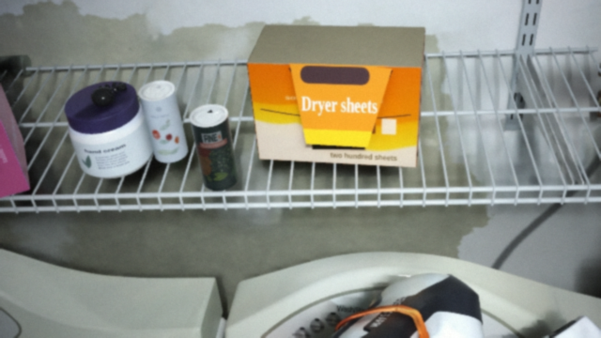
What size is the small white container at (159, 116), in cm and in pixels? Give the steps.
True size ≈ 9.9 cm
Edge pixels: (154, 80), (171, 162)
Size in the image = √((171 − 154)² + (162 − 80)²) = 84 px
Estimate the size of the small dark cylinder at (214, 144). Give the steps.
True size ≈ 9.8 cm
Edge pixels: (206, 105), (224, 189)
Size in the image = √((224 − 206)² + (189 − 105)²) = 86 px
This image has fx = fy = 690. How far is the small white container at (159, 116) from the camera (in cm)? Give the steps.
Depth = focal length × true size ÷ size in the image = 690 × 9.9 ÷ 84 = 81.3 cm
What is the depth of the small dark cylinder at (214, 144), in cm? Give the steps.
Depth = focal length × true size ÷ size in the image = 690 × 9.8 ÷ 86 = 78.6 cm
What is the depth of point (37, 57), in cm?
106.6
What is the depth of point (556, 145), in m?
0.820
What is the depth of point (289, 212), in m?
1.236
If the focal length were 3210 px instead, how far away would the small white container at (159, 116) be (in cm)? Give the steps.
Depth = focal length × true size ÷ size in the image = 3210 × 9.9 ÷ 84 = 378.3 cm
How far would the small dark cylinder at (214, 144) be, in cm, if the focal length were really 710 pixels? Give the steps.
Depth = focal length × true size ÷ size in the image = 710 × 9.8 ÷ 86 = 80.9 cm
